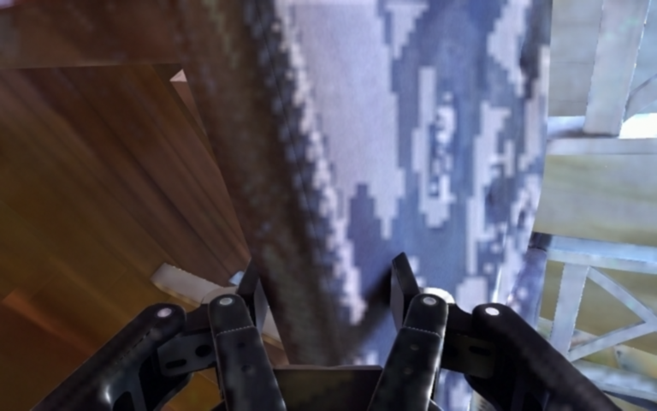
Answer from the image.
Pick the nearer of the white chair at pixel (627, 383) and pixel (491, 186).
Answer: Pixel (491, 186) is closer to the camera.
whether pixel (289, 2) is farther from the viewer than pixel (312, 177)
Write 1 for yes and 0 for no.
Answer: 0
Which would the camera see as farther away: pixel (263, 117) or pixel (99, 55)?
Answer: Pixel (99, 55) is further away.
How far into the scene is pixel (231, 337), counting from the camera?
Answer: The camera is 10.8 centimetres from pixel (231, 337).
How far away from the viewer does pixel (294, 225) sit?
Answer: Depth: 12.4 centimetres.
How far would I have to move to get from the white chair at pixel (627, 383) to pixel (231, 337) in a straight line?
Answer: It comes to 107.1 centimetres.
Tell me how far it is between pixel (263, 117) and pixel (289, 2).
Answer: It comes to 2.8 centimetres.
